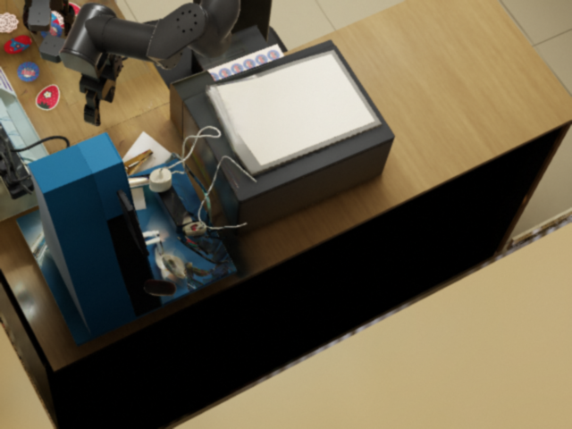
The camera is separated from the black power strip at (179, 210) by 8.9 feet.
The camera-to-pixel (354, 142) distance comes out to 8.9 feet.
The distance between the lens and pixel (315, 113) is 9.0 feet.
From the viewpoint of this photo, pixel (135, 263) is 8.4 feet away.
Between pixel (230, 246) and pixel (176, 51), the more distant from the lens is pixel (230, 246).
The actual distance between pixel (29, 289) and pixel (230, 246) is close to 1.5 feet.
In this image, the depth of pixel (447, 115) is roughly 9.8 feet.
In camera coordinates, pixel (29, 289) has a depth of 8.8 feet.
